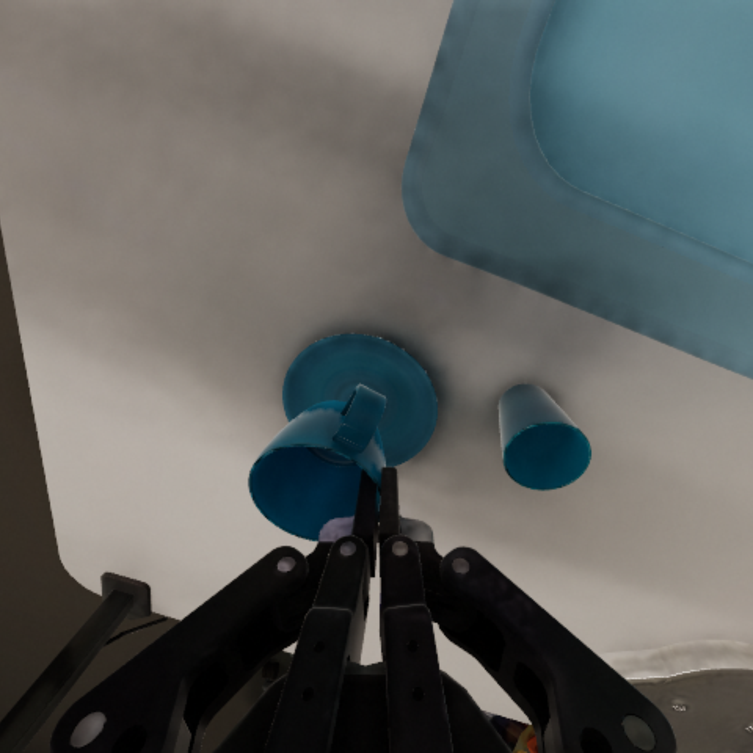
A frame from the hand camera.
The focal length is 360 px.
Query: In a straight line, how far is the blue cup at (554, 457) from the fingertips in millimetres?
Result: 102 mm
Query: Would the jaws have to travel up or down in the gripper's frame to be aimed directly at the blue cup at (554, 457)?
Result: down
